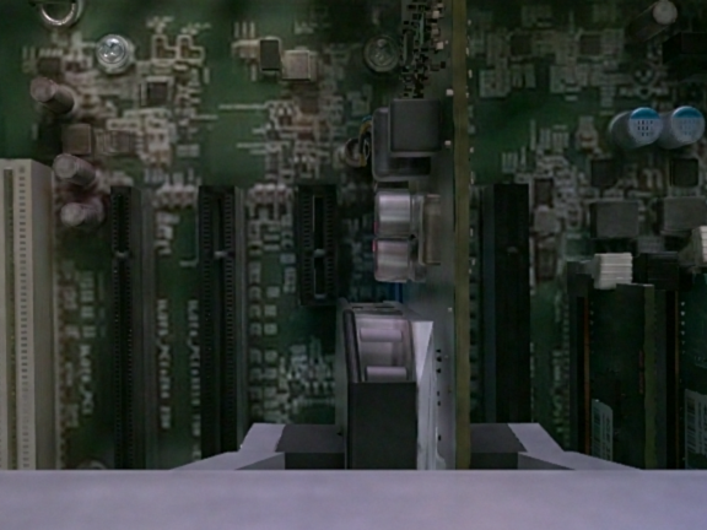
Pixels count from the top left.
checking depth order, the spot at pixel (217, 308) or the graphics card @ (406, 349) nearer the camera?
the graphics card @ (406, 349)
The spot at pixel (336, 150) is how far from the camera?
6.3 in
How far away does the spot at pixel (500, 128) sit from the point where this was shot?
6.4 in
